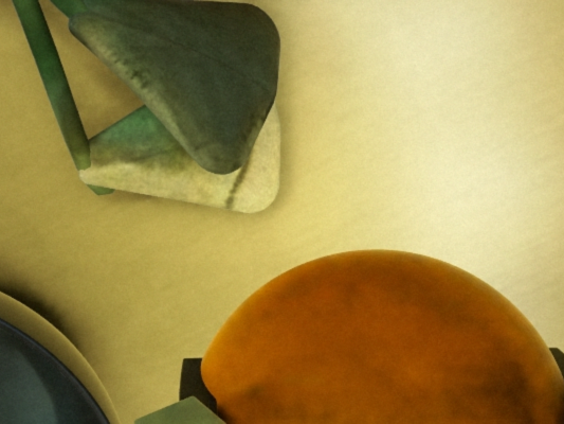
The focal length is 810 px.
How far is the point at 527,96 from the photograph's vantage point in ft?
1.045

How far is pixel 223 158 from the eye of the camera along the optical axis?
25.8 centimetres

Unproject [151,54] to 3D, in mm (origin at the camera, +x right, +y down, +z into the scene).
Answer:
(-40, -49, 251)

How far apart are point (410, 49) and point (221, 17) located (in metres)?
0.078

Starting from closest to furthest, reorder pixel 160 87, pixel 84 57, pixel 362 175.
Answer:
pixel 160 87, pixel 84 57, pixel 362 175

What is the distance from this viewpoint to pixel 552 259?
1.101 feet

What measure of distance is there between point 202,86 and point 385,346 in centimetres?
14.7

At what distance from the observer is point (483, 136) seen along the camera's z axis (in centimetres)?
32.0

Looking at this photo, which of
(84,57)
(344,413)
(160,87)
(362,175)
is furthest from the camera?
(362,175)

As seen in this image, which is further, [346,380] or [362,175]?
[362,175]

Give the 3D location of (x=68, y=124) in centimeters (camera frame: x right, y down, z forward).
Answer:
(-7.0, -2.9, 26.5)

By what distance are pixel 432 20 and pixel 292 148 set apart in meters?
0.071

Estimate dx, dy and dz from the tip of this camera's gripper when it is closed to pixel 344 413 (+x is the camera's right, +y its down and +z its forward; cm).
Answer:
(-0.8, -0.5, -4.3)

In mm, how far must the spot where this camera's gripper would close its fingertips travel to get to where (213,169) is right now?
108

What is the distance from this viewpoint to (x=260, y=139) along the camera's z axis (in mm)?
298

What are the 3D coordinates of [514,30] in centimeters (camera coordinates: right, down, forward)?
(8.9, -6.9, 31.2)

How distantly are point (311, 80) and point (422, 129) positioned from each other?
0.048m

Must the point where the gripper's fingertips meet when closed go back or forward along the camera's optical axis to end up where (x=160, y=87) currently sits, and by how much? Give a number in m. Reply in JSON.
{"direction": "forward", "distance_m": 0.080}

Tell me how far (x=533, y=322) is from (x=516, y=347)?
214 mm

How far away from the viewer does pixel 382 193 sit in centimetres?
32.1

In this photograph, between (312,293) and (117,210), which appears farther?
(117,210)

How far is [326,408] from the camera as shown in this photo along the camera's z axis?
12.8 cm

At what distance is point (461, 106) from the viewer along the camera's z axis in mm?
316

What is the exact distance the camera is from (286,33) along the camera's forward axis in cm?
30.3

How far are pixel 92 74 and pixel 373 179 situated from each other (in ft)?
0.375

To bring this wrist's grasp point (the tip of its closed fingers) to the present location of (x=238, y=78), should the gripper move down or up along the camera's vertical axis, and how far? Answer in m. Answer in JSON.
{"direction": "up", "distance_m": 0.080}
